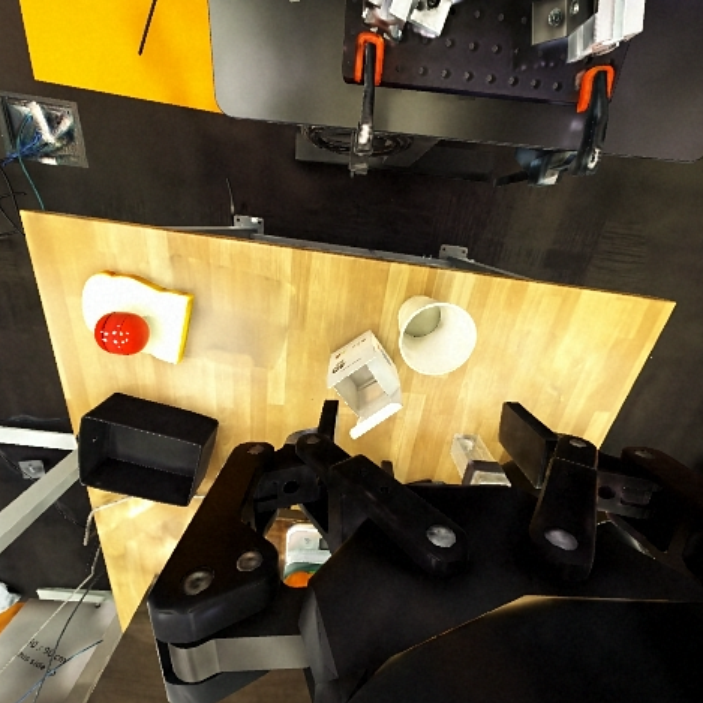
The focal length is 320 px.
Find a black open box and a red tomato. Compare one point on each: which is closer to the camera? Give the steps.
Black open box: at (132, 430), depth ≈ 52.9 cm
Red tomato: at (113, 321), depth ≈ 40.0 cm
Compare the depths: 40.0 < 52.9
Closer to the camera: red tomato
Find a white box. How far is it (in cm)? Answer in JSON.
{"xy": [370, 393], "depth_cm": 47.4}
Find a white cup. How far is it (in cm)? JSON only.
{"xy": [423, 339], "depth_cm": 47.0}
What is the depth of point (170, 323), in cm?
45.1
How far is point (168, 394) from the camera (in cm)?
51.3
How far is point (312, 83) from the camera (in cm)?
36.1
